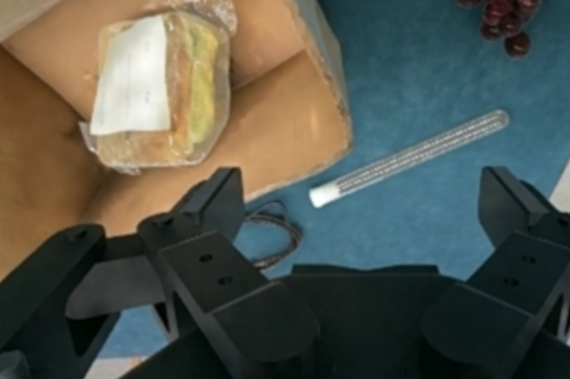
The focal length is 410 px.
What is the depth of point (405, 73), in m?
0.364
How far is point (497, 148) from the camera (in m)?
0.422
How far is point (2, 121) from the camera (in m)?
0.283
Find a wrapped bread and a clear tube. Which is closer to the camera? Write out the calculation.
Wrapped bread: at (155, 101), depth: about 25.9 cm
Clear tube: at (472, 130), depth: about 38.4 cm
Compare the depths: 25.9 < 38.4
Closer: wrapped bread
